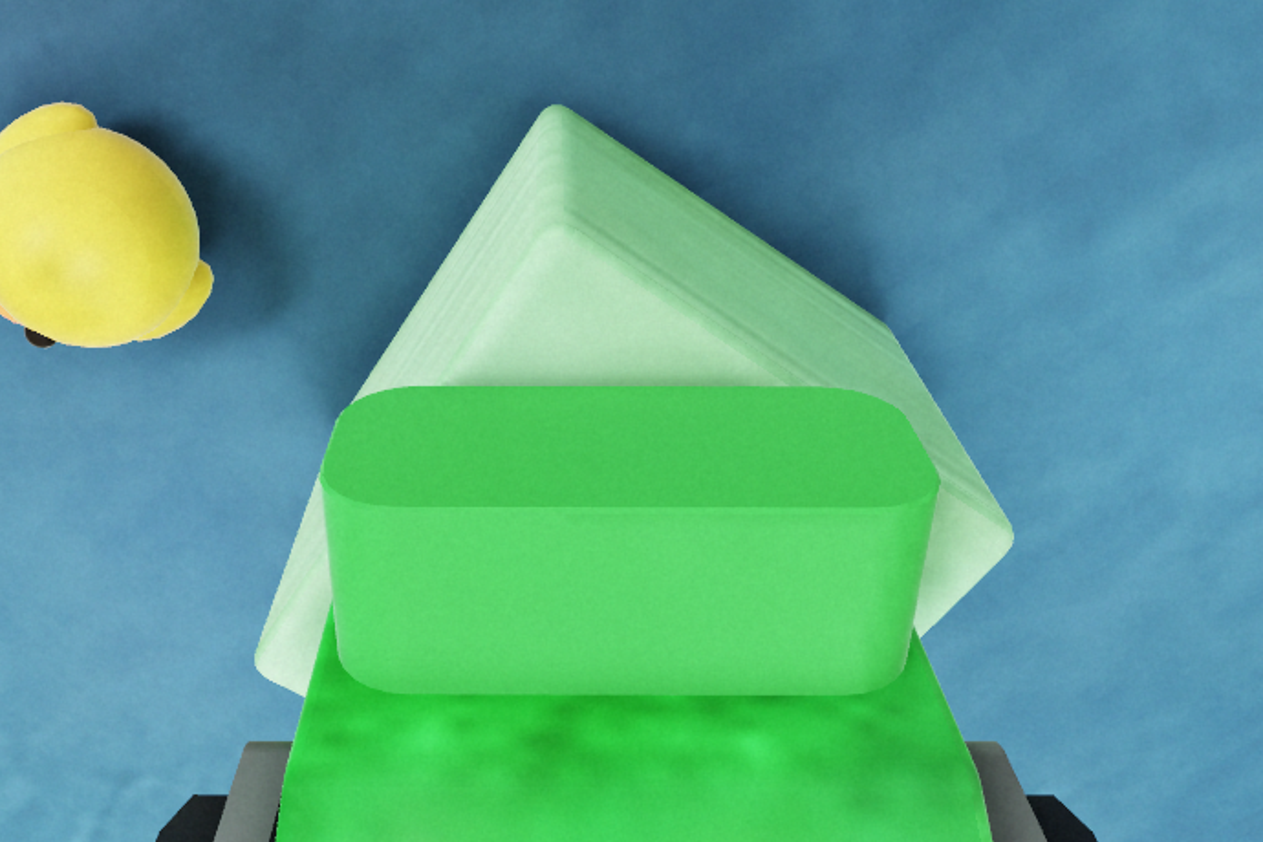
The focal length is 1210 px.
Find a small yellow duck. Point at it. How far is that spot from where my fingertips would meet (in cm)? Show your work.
Where the fingertips would meet: at (618, 813), depth: about 12.8 cm
Small yellow duck: at (108, 248), depth: about 16.7 cm
Forward = object depth - fingertip depth = 16.7 - 12.8 = 3.9 cm
Right of the fingertips: about -6.8 cm
Down from the fingertips: about -6.8 cm
Total distance = sqrt(forward^2 + right^2 + down^2) = sqrt(3.9^2 + (-6.8)^2 + (-6.8)^2) = 10.4 cm
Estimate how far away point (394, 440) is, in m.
0.117
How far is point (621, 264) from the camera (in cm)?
13.0
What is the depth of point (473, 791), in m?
0.107
